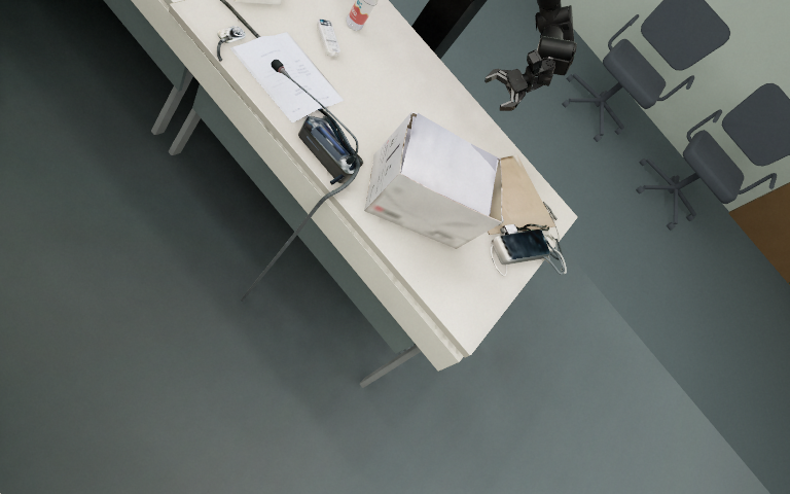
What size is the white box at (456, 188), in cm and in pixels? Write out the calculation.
Actual size ≈ 41.7 cm
Edges: (373, 154), (501, 207)
Apparent size = √((501 - 373)² + (207 - 154)²) = 139 px
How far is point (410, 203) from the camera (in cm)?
141.2
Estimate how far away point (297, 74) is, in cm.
157.0
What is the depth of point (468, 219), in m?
1.435
